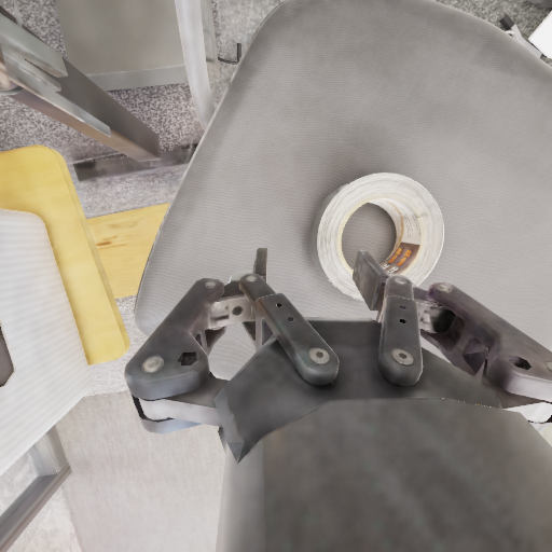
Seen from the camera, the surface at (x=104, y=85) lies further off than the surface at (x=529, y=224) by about 60.0 cm.
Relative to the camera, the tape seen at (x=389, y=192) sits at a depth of 23.7 cm.
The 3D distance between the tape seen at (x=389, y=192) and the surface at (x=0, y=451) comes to 45.0 cm.
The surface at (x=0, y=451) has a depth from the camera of 25.6 cm.
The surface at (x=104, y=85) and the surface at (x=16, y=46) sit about 78.1 cm from each other.
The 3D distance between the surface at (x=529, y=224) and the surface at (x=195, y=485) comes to 156.0 cm.
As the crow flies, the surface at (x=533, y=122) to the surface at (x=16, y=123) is 143.5 cm.
